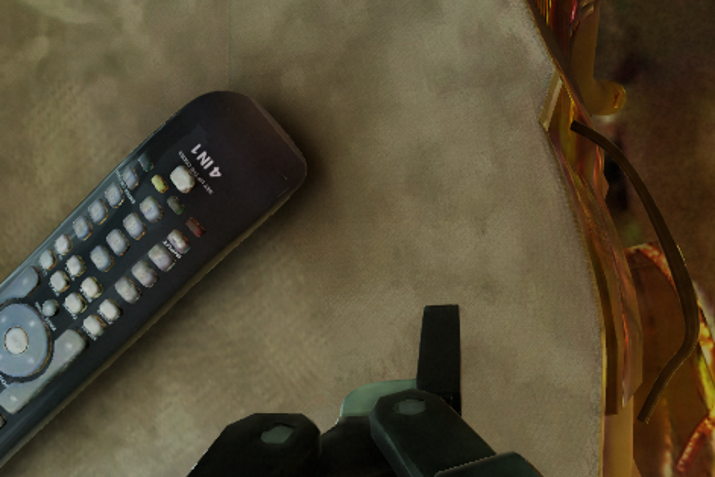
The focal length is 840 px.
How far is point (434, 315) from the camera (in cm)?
15.7
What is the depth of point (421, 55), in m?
0.284
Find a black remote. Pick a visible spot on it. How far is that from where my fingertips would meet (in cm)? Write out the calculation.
Where the fingertips would meet: at (601, 336), depth ~ 17.3 cm
Black remote: at (155, 216), depth ~ 27.6 cm
Ahead = object depth - fingertip depth = 27.6 - 17.3 = 10.3 cm
Right of the fingertips ~ -13.2 cm
Down from the fingertips ~ -3.0 cm
Distance = sqrt(ahead**2 + right**2 + down**2) = sqrt(10.3**2 + (-13.2)**2 + (-3.0)**2) = 17.0 cm
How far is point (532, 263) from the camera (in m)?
0.271
